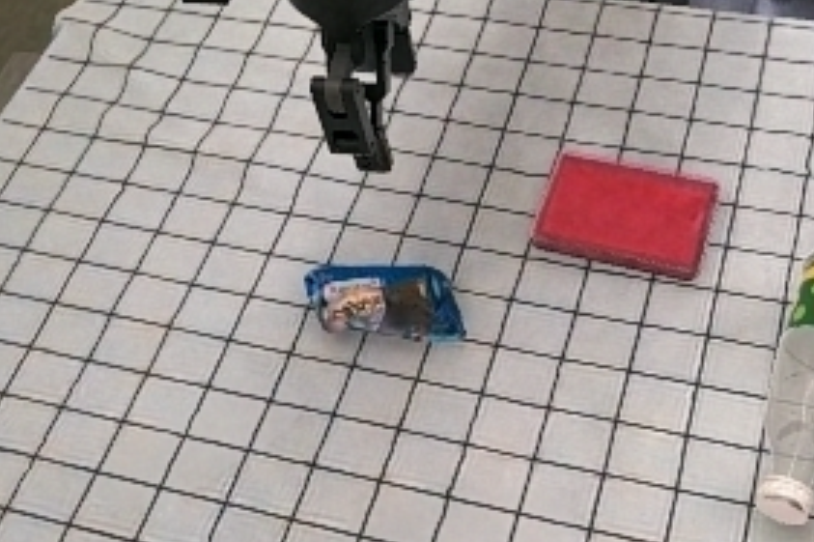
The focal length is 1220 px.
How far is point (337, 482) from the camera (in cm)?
80.5
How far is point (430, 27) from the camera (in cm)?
104.8
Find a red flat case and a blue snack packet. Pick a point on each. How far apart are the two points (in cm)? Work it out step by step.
Red flat case: at (630, 213), depth ≈ 89.7 cm
Blue snack packet: at (418, 294), depth ≈ 84.0 cm
Offset across the image ≈ 15.9 cm
Depth offset = 89.7 − 84.0 = 5.7 cm
Total distance = √(offset across the image² + depth offset²) = √(15.9² + 5.7²) = 16.9 cm
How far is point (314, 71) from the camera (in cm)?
102.3
